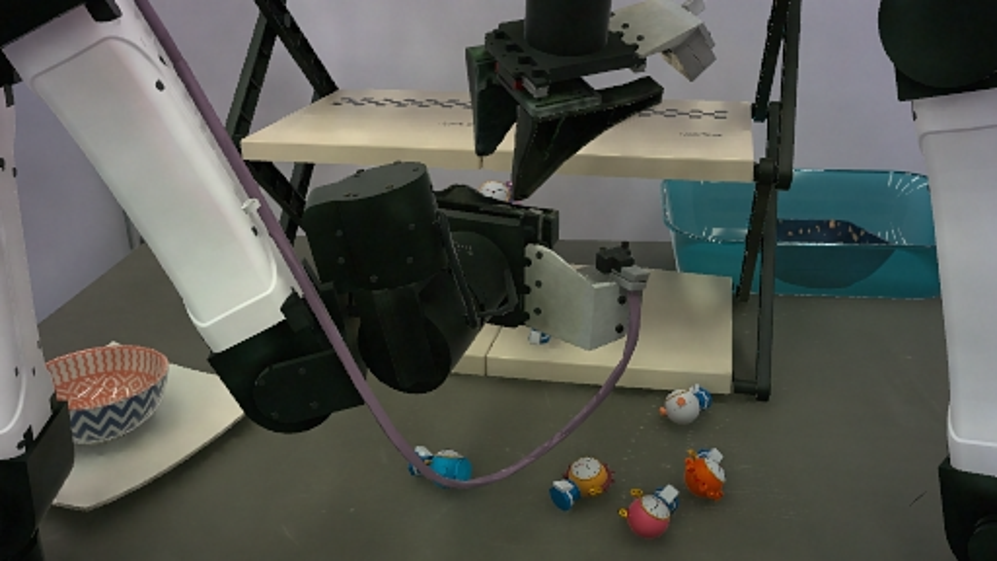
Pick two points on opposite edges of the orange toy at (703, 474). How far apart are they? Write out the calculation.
True size ≈ 2.9 cm
Edge pixels: (685, 474), (723, 474)
Size in the image = 723 - 685 = 38 px
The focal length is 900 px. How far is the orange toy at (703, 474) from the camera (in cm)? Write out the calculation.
Distance from the camera = focal length × true size / size in the image = 900 × 2.9 / 38 = 68.7 cm
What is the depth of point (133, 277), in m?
1.133
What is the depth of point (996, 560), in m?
0.450
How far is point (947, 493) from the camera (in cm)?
47.4
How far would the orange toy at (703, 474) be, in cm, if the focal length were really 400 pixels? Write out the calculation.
Distance from the camera = focal length × true size / size in the image = 400 × 2.9 / 38 = 30.5 cm
